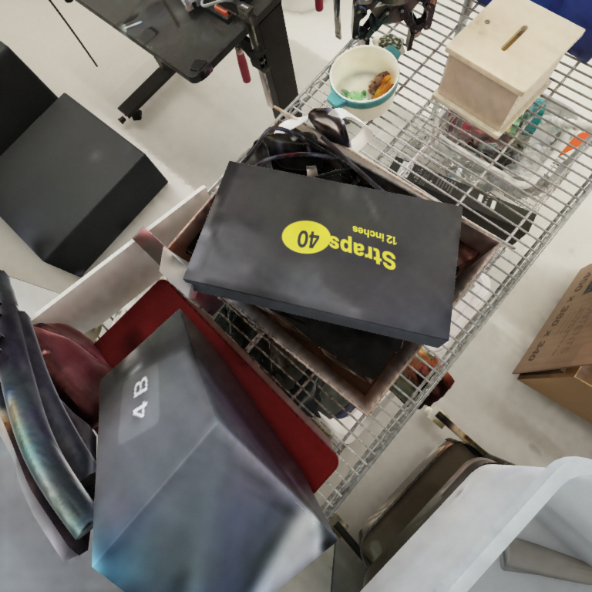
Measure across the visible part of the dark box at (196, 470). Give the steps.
Physical span ≈ 19.7 cm
Edge pixels: (92, 543), (267, 422)
Apparent span = √((267 - 92)² + (543 - 422)²) = 213 px
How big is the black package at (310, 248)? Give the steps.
Physical span ≈ 26.4 cm
Edge pixels: (202, 227), (455, 278)
Apparent span = √((455 - 202)² + (278 - 227)²) = 258 px
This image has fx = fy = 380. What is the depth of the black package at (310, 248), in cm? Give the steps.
Depth = focal length × physical span / apparent span = 380 × 26.4 / 258 = 38.9 cm
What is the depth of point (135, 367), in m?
0.402
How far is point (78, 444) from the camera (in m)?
0.328
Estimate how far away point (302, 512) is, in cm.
34.6
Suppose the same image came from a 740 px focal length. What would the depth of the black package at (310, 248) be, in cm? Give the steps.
Depth = focal length × physical span / apparent span = 740 × 26.4 / 258 = 75.7 cm
